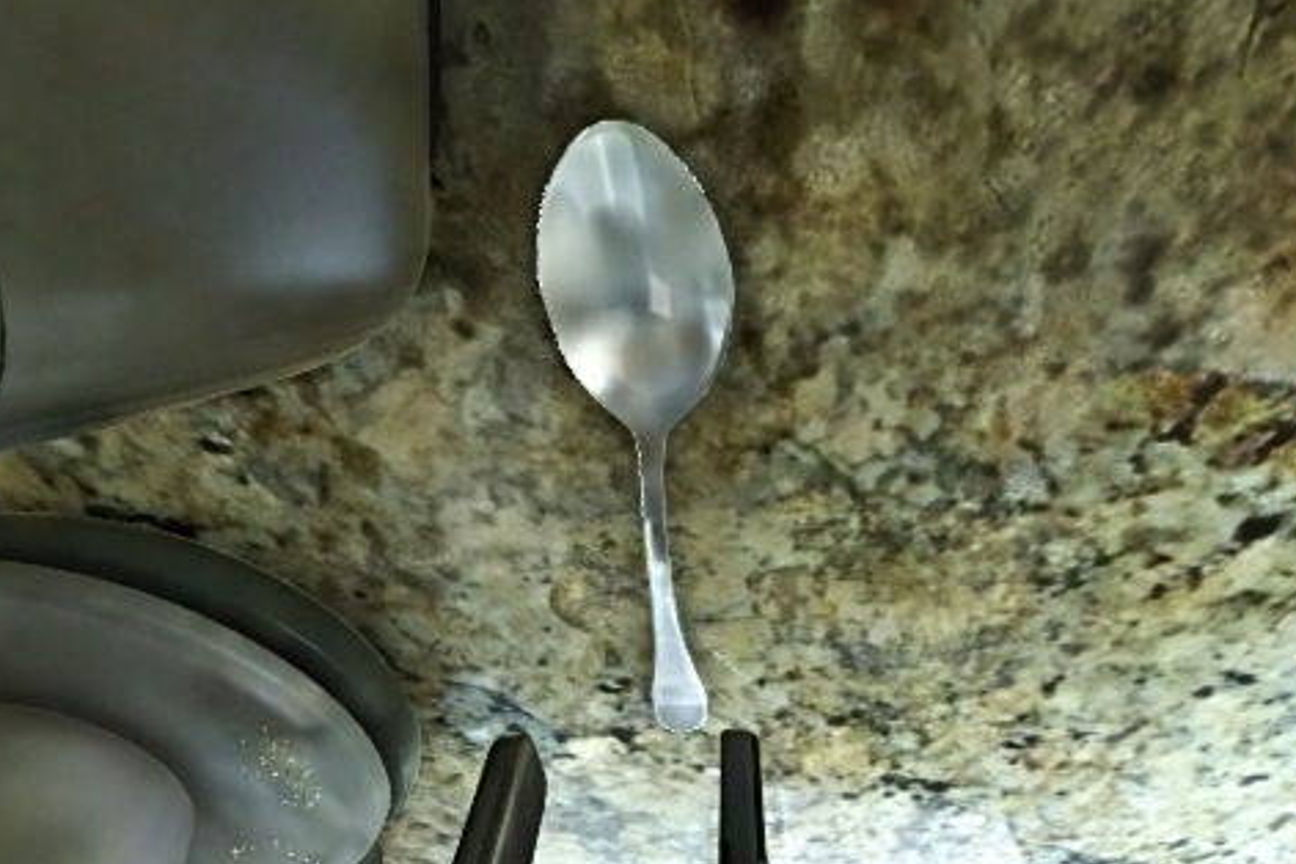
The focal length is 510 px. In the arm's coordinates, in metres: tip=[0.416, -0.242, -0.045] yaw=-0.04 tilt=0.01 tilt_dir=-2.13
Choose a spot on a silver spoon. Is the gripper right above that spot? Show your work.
Silver spoon: pixel (656, 273)
Spot straight below the gripper: (659, 601)
Offset right in the picture ≈ 0.003 m
Offset up in the picture ≈ 0.086 m
Picture right, in the arm's axes = (cos(yaw), sin(yaw)) = (cos(-0.04), sin(-0.04)) = (0.999, -0.040)
Picture up, in the arm's axes = (-sin(yaw), cos(yaw)) = (0.040, 0.999)
Move = offset right * picture right + offset up * picture up = 0.003 * (0.999, -0.040) + 0.086 * (0.040, 0.999) = (0.006, 0.086) m
New position = tip + move = (0.416, -0.242) + (0.006, 0.086) = (0.422, -0.156) m
Length of the move = sqrt(0.006^2 + 0.086^2) = 0.086 m
Lined up (within 0.02 m)? 0.086 >= 0.02, so no
